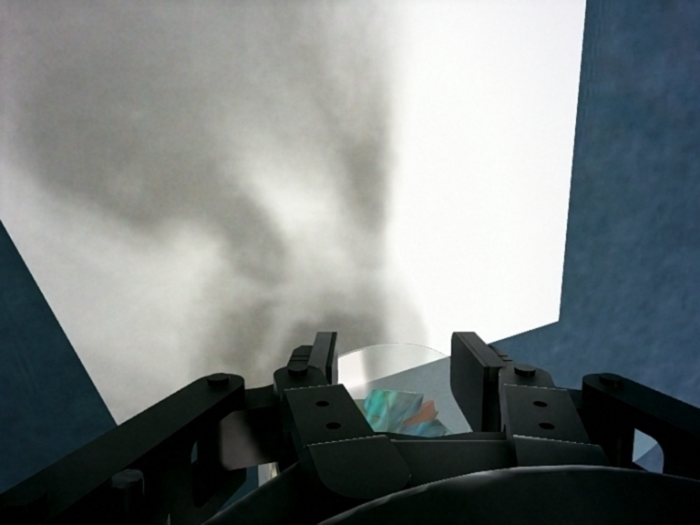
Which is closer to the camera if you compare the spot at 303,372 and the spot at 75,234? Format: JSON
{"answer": "spot at 303,372"}
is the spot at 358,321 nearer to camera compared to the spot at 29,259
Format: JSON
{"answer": false}
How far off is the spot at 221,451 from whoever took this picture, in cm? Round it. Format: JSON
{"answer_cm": 11}
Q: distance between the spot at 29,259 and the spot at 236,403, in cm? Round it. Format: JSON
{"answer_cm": 12}
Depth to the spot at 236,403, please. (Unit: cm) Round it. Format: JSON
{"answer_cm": 11}
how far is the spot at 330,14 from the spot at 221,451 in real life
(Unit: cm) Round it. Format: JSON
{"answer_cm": 14}
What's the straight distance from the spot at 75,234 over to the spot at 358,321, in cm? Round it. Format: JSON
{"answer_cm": 12}
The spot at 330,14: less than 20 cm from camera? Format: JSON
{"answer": true}
